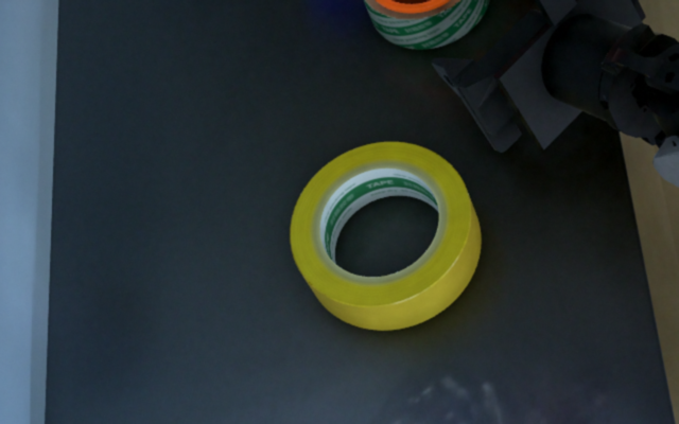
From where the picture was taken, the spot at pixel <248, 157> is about 102.4 cm away.
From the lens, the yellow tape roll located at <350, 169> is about 95.3 cm away.
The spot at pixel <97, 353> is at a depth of 98.2 cm.
